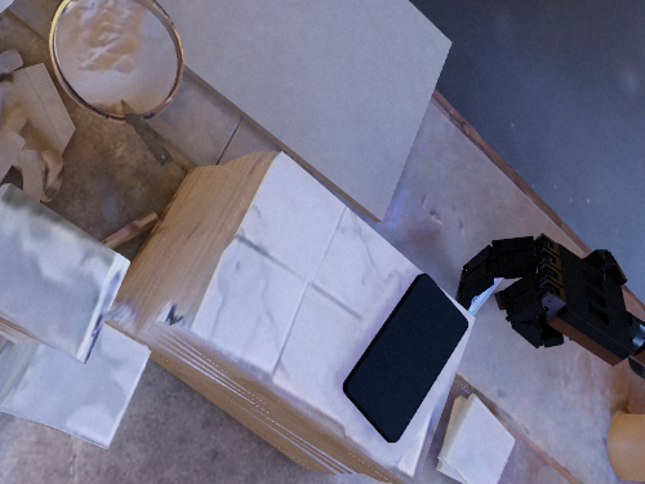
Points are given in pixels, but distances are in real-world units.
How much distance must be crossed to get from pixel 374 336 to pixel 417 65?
0.466m

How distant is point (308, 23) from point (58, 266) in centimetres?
62.2

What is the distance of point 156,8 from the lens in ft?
3.318

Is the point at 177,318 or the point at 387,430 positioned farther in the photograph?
the point at 387,430

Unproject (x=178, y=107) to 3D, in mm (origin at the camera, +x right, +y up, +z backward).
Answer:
(-161, 150, -1070)

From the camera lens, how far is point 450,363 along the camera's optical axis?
1.046m

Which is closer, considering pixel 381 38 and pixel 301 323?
pixel 301 323

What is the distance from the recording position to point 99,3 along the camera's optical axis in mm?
981

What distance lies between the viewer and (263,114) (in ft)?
3.698

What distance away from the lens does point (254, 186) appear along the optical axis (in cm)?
92.5

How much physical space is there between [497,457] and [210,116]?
0.600 metres

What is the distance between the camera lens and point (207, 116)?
1.092 m

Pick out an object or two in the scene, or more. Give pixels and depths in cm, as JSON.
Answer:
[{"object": "big tile block", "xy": [130, 324], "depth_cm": 93.2}]

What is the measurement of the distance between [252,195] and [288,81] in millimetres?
280

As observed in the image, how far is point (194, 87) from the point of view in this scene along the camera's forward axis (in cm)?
108.6

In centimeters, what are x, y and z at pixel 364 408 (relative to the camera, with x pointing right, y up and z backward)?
(4.1, -16.4, -95.2)

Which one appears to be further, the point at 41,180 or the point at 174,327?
the point at 41,180

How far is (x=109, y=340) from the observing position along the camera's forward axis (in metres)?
0.865
